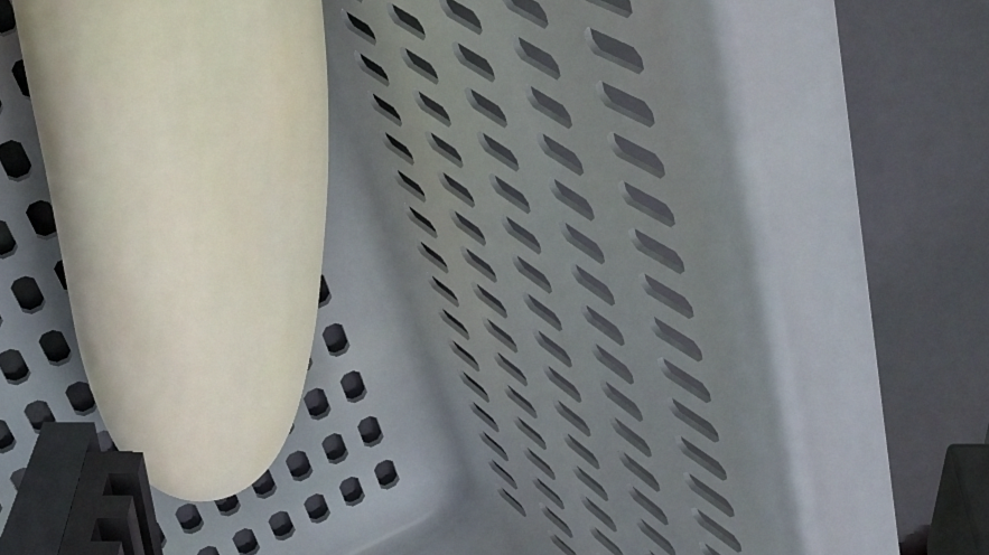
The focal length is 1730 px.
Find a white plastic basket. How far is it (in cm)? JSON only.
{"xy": [763, 326], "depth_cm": 20.1}
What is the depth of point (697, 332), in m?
0.217
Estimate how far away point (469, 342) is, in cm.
29.1
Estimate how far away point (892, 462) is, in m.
0.399
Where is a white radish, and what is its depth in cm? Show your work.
Location: (151, 8)
Opposite edges: (44, 163), (328, 128)
Apparent size = sqrt((328 - 44)^2 + (163 - 128)^2) = 286 px
True size ≈ 3.9 cm
Distance from the camera = focal length * true size / apparent size = 1730 * 3.9 / 286 = 23.6 cm
